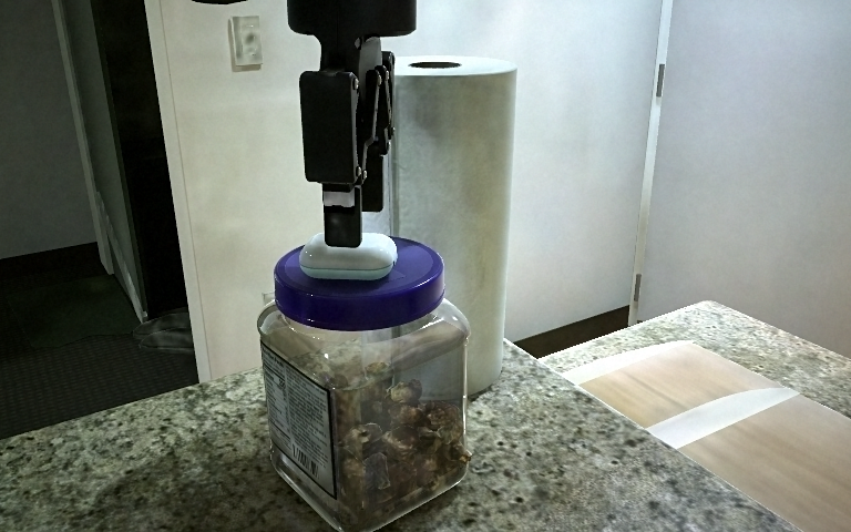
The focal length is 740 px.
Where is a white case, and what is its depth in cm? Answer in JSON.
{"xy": [316, 259], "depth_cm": 46.0}
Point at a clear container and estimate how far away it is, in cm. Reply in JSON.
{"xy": [408, 387], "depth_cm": 47.7}
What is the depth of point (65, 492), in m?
0.55
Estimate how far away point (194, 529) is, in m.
0.51
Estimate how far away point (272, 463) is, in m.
0.58
